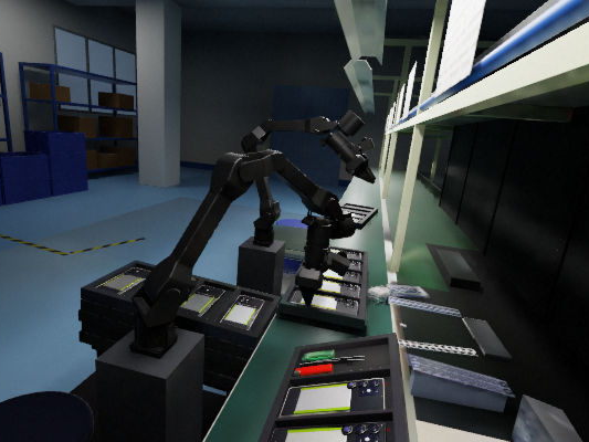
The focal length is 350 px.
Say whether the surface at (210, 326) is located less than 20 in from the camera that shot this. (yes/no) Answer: No
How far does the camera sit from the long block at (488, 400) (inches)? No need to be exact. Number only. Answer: 25
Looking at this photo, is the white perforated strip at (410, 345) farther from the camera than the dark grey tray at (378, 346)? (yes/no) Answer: Yes
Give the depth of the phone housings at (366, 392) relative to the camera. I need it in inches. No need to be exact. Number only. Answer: 22
